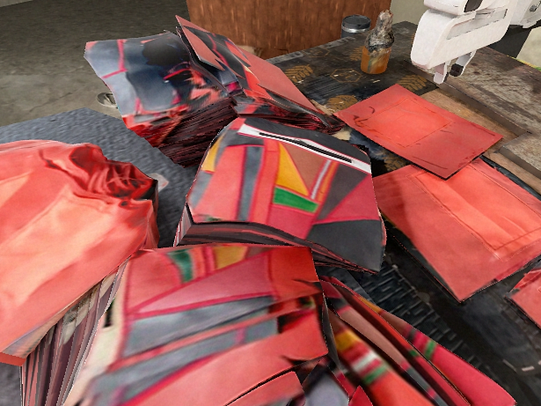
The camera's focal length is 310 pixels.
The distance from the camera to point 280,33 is 168.4 cm.
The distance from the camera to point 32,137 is 63.4 cm.
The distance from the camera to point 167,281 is 26.8 cm.
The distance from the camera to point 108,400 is 18.2 cm.
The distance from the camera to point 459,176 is 48.4 cm.
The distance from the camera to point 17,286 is 33.4 cm.
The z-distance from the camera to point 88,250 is 35.9 cm.
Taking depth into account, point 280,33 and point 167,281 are 172.2 cm apart.
